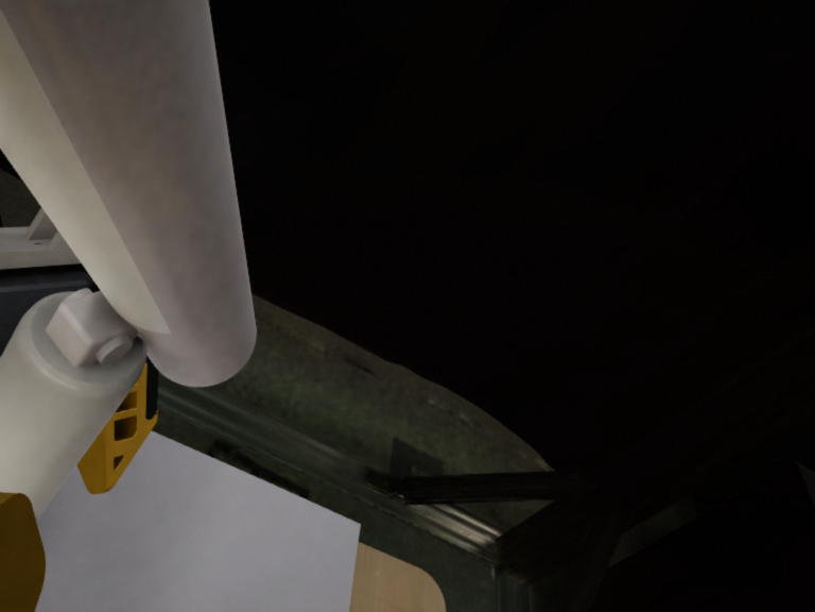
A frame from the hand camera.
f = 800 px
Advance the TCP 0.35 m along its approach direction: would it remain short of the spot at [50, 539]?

no

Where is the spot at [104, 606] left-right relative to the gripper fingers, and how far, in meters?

left by 0.192 m

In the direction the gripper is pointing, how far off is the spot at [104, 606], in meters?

0.234 m

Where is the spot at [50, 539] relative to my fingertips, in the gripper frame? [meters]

left by 0.227 m / down by 0.280 m / forward by 0.255 m

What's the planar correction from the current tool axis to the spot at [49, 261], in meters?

left by 0.123 m / down by 0.040 m

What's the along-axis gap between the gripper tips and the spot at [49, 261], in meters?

0.146 m

